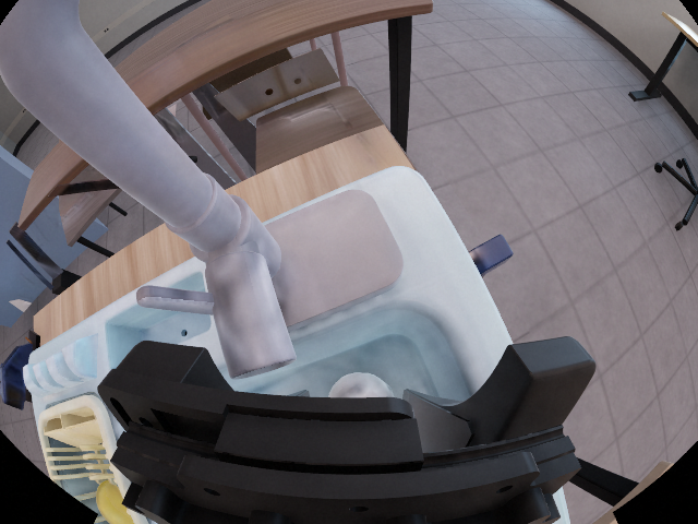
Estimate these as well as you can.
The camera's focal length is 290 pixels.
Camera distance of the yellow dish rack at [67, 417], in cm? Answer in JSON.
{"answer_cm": 12.6}
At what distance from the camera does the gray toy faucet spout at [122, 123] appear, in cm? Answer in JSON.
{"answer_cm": 4.2}
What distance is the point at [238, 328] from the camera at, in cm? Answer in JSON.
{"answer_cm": 8.2}
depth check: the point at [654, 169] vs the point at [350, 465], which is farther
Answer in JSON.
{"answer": "point at [654, 169]"}
